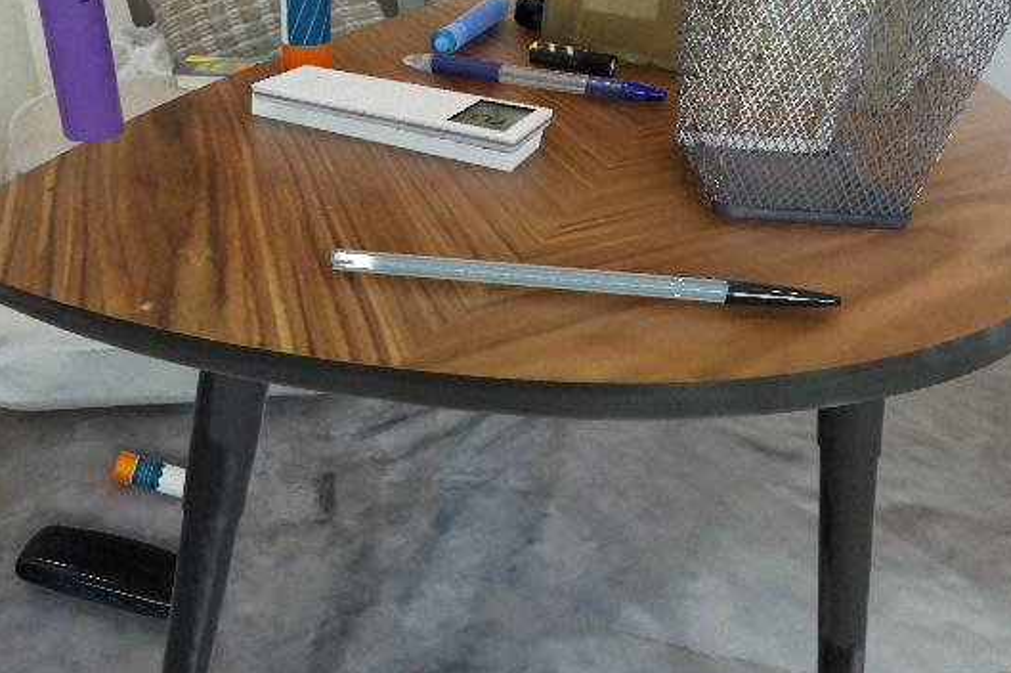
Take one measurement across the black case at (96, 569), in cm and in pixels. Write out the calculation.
Physical span ≈ 6.0 cm
Edge pixels: (88, 602), (106, 531)
Apparent span = √((106 - 88)² + (602 - 531)²) = 73 px
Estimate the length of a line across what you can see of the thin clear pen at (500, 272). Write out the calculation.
Physical span ≈ 11.6 cm
Edge pixels: (330, 258), (728, 291)
Apparent span = √((728 - 330)² + (291 - 258)²) = 399 px
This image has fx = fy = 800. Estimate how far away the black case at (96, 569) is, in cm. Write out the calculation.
Distance from the camera = focal length · physical span / apparent span = 800 · 6.0 / 73 = 65.8 cm
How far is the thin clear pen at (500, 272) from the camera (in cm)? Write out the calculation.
Distance from the camera = focal length · physical span / apparent span = 800 · 11.6 / 399 = 23.3 cm
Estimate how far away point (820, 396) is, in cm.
22.2
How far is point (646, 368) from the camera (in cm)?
20.9
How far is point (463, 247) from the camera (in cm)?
26.6
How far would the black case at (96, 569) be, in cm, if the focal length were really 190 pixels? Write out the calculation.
Distance from the camera = focal length · physical span / apparent span = 190 · 6.0 / 73 = 15.6 cm
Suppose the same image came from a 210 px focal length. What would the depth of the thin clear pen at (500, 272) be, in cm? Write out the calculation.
Distance from the camera = focal length · physical span / apparent span = 210 · 11.6 / 399 = 6.1 cm
